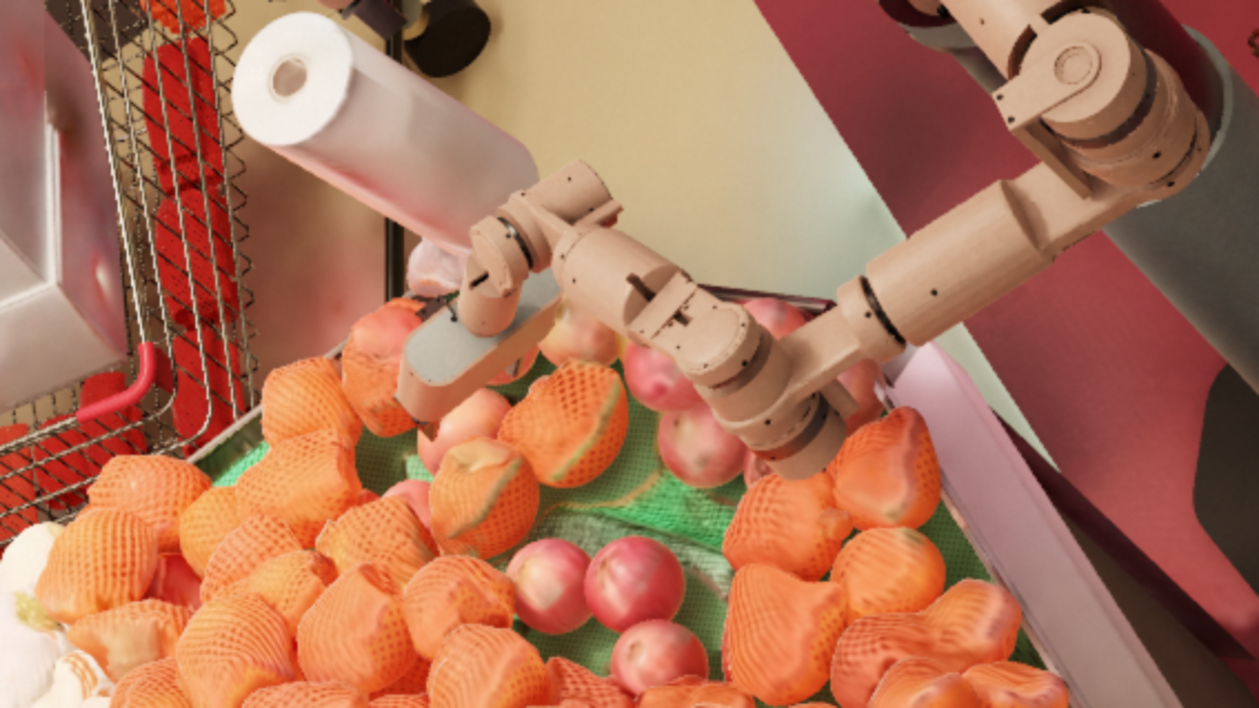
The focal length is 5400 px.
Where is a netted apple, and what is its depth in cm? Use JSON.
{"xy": [238, 646], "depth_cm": 433.7}
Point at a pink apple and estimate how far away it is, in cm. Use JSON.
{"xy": [651, 640], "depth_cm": 430.7}
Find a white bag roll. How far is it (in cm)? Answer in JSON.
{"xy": [471, 169], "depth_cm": 444.8}
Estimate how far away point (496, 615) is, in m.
4.347
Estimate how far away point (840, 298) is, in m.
3.956
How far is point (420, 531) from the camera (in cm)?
449.0
